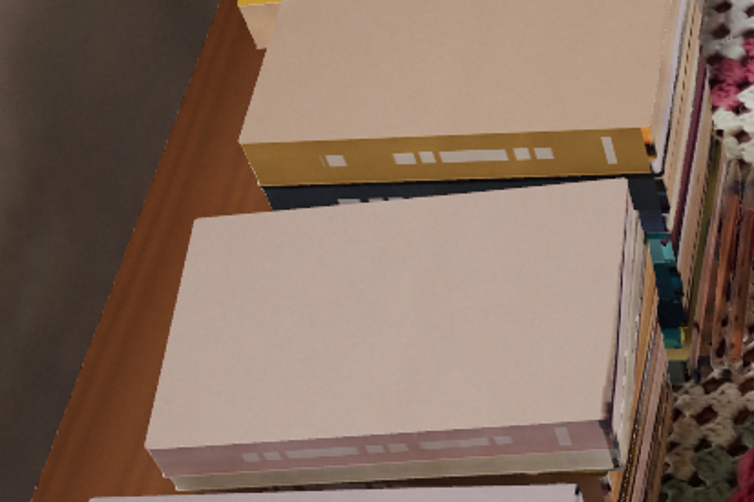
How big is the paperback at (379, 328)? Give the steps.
Physical size ≈ 21.8 cm
Opposite edges: (168, 342), (627, 313)
Apparent size = √((627 - 168)² + (342 - 313)²) = 460 px
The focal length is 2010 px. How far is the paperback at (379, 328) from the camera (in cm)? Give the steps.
Distance = focal length · physical size / apparent size = 2010 · 21.8 / 460 = 95.3 cm
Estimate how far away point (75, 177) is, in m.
1.455
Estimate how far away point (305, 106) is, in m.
1.011
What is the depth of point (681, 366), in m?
1.074
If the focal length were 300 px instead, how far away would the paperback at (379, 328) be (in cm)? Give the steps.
Distance = focal length · physical size / apparent size = 300 · 21.8 / 460 = 14.2 cm
